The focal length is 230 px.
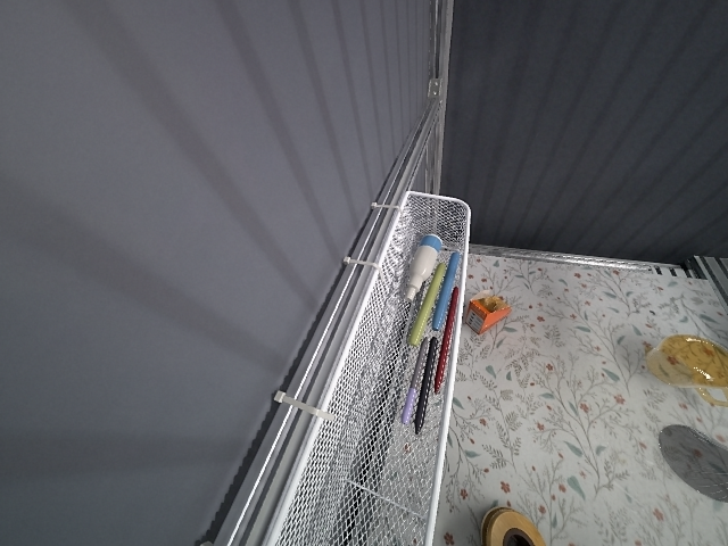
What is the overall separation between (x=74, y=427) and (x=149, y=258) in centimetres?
6.2

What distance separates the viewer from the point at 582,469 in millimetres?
440

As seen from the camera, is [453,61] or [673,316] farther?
[673,316]

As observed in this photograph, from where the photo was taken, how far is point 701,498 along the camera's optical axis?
393mm

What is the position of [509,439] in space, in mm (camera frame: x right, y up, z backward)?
(311, -357, -486)

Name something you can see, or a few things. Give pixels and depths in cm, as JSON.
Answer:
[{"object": "grey lilac pen", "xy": [406, 413], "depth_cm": 23.5}, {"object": "glue bottle", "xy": [420, 273], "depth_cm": 31.5}, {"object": "yellow glass coffee pot", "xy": [672, 364], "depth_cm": 45.0}, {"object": "red pen", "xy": [445, 338], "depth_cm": 27.9}, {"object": "grey dripper", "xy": [704, 457], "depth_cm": 38.9}, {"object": "orange coffee filter holder", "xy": [482, 322], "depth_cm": 57.2}]

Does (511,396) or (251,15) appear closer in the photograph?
(251,15)

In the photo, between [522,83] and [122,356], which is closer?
[122,356]

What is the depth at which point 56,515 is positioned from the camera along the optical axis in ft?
0.257

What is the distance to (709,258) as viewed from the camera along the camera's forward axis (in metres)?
0.630

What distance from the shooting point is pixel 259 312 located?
0.150m

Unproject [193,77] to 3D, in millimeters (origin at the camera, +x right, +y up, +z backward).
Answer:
(-71, 82, -95)

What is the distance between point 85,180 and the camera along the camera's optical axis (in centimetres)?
7.3

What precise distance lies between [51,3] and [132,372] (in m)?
0.118

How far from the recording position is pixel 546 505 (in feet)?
1.383

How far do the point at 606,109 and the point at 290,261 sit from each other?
71.1 cm

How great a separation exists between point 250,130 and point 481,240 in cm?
88.2

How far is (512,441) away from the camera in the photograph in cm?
48.3
